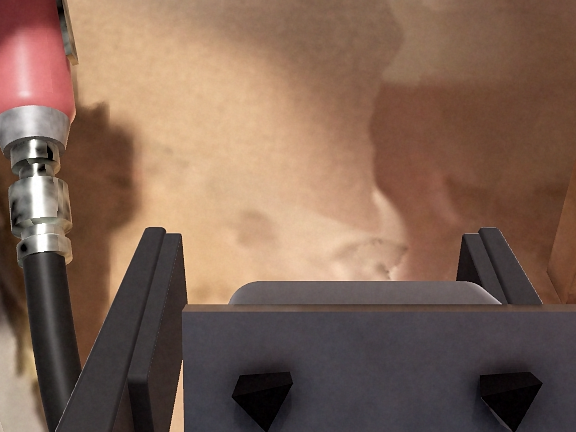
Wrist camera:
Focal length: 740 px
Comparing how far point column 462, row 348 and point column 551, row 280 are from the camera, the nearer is point column 462, row 348.
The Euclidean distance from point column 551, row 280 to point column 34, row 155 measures 19.7cm.
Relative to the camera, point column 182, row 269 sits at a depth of 14.5cm.
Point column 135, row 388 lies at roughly 11.0cm from the camera.
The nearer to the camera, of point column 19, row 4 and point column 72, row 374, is point column 72, row 374.
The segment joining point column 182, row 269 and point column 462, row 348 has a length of 10.1cm.
